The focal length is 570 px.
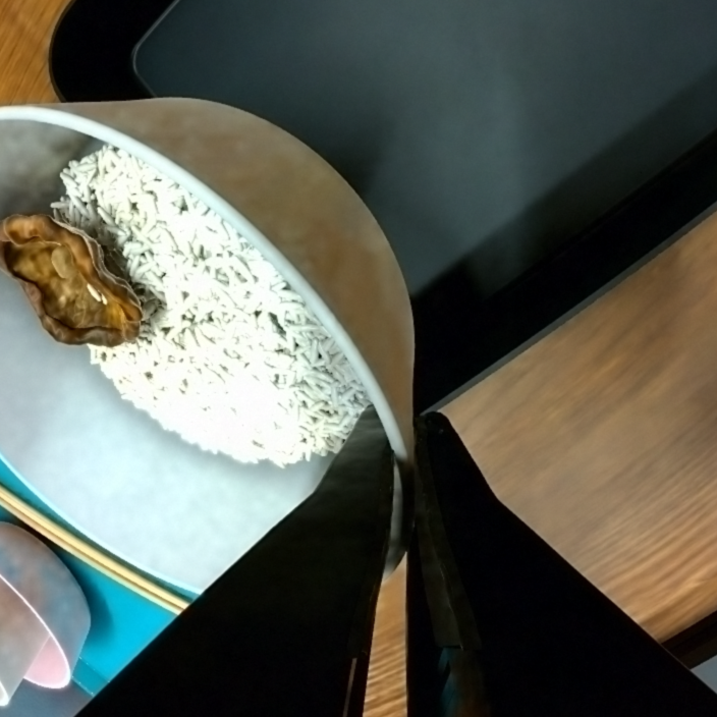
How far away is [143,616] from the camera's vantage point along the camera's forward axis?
12.18 inches

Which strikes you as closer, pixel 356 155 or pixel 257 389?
pixel 257 389

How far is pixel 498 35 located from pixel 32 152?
0.480ft

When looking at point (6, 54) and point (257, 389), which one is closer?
point (257, 389)

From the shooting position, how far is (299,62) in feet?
0.600

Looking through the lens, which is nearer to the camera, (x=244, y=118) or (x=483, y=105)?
(x=244, y=118)

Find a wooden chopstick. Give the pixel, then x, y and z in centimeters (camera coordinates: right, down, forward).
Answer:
(49,521), at (-18.2, 9.6, 29.3)

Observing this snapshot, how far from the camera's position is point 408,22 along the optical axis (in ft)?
0.556

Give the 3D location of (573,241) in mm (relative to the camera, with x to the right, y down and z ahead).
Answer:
(73, -39, 181)

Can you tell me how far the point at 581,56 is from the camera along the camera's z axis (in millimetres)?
160

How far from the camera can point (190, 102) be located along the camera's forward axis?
0.091 meters

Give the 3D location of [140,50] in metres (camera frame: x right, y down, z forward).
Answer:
(-0.090, -0.121, 0.194)

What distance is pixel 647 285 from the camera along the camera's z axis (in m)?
0.184

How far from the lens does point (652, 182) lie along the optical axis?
0.549 feet

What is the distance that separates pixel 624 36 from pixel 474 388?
0.139m

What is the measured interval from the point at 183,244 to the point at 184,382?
0.043m

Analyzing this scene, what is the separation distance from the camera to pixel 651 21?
14.9cm

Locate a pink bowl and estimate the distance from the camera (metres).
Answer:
[70, 631], 0.284 metres

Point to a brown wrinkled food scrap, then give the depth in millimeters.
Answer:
[68,259], 114 millimeters

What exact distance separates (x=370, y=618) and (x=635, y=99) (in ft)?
0.597
